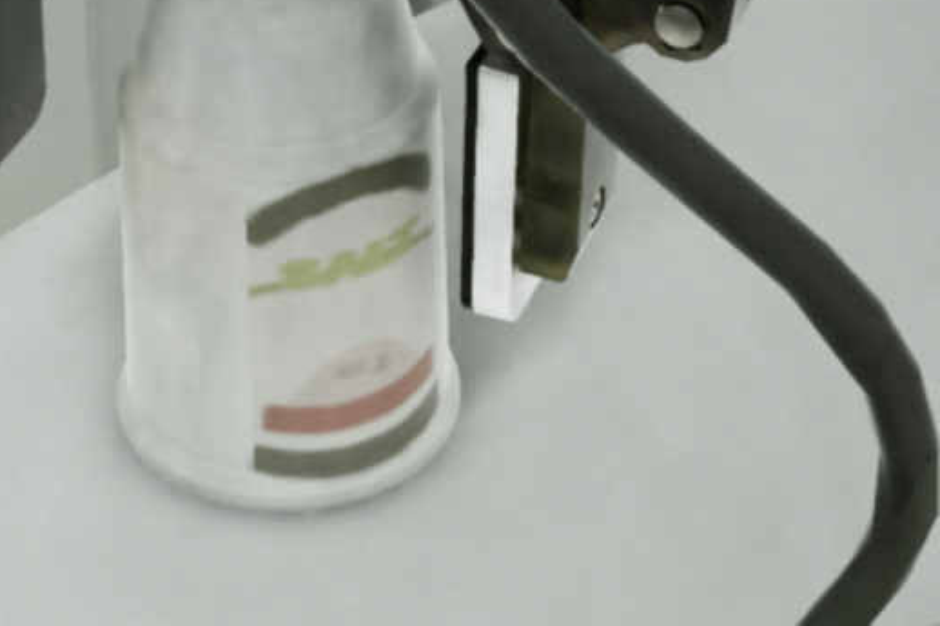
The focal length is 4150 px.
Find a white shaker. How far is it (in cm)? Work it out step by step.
Location: (342, 146)
Endpoints: (123, 241), (444, 241)
Size in the image = 444 - 123 = 321 px
Real size ≈ 3.9 cm
Depth = focal length * real size / size in the image = 4150 * 3.9 / 321 = 50.4 cm
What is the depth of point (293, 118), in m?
0.486
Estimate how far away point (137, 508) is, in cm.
51.9
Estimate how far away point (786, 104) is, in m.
0.585
